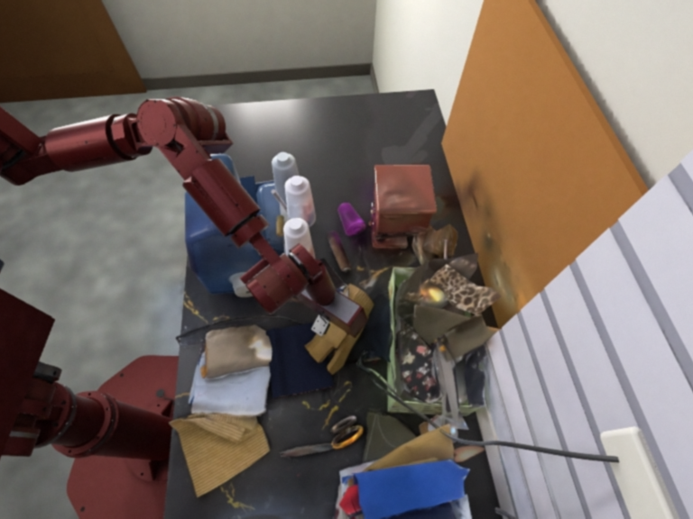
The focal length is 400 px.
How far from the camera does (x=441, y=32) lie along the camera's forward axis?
1.233 metres

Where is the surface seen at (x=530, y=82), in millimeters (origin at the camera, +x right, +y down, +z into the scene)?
(331, -320, 717)

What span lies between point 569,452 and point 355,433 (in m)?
0.475

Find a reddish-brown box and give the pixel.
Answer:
(398, 208)

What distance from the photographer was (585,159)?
23.31 inches

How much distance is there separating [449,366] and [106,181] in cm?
213.0

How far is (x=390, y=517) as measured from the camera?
25.38 inches

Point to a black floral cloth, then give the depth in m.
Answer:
[419,382], 0.783 m

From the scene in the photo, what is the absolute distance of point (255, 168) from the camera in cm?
118.7

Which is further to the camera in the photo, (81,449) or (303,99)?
(303,99)

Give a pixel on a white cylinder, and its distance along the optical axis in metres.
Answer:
(298, 206), 0.795 metres

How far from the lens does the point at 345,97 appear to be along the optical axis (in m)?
1.336

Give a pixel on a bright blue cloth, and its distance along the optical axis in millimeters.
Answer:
(441,487), 654 millimeters

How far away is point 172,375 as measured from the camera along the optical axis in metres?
1.437

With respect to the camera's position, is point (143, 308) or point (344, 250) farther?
point (143, 308)

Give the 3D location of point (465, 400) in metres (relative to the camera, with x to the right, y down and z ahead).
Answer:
(0.235, 0.280, 0.788)

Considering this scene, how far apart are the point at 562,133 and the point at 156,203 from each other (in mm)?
1978

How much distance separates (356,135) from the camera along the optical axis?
1.253 meters

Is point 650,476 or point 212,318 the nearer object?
point 650,476

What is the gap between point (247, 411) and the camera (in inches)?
32.60

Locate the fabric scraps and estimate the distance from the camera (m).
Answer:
(444, 287), 0.844 m

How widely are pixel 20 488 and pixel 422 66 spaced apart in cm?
215.3
